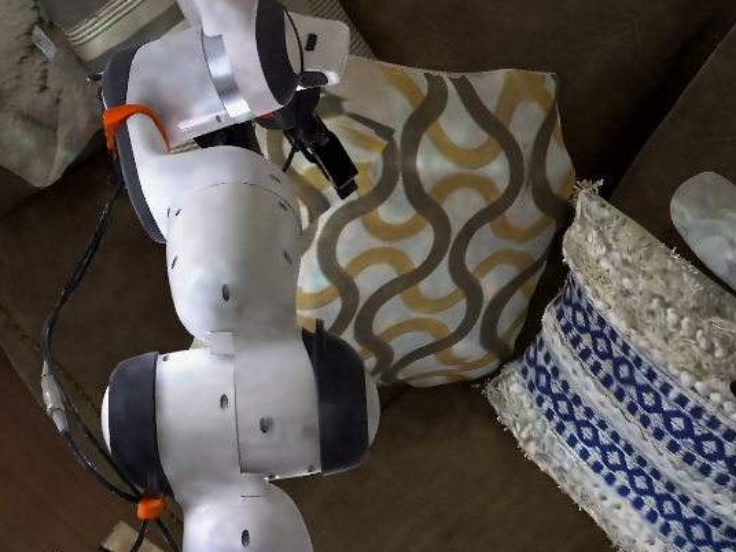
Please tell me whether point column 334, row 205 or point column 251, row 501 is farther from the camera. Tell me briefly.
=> Point column 334, row 205.
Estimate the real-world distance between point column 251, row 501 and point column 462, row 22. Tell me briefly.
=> The distance is about 1.03 meters.
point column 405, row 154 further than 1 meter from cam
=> yes
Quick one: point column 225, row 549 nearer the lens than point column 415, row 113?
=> yes
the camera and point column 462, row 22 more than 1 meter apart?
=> yes
